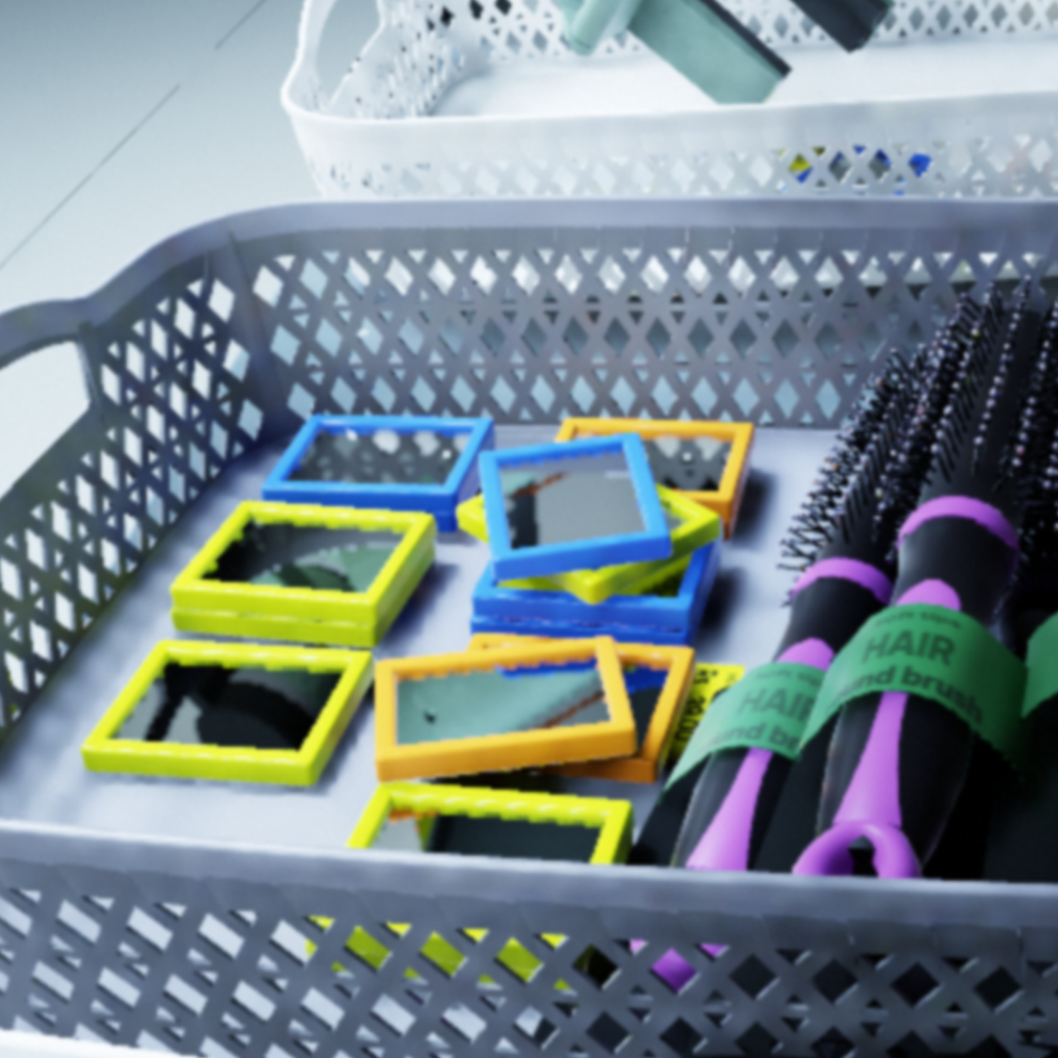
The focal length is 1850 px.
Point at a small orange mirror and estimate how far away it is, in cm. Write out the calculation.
Location: (416, 704)
Endpoints: (374, 722), (627, 695)
Apparent size = sqrt((627 - 374)^2 + (722 - 695)^2) = 254 px
Actual size: about 5.2 cm
Depth = focal length * actual size / apparent size = 1850 * 5.2 / 254 = 37.9 cm
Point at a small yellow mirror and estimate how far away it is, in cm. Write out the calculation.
Location: (292, 709)
Endpoints: (111, 703), (349, 719)
Apparent size = sqrt((349 - 111)^2 + (719 - 703)^2) = 239 px
Actual size: about 5.4 cm
Depth = focal length * actual size / apparent size = 1850 * 5.4 / 239 = 41.8 cm
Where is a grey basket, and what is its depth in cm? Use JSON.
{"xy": [173, 884], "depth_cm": 28.3}
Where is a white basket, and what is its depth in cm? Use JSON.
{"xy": [1046, 120], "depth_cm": 55.4}
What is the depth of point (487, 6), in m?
0.797
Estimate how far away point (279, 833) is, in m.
0.378
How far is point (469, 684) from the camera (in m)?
0.398
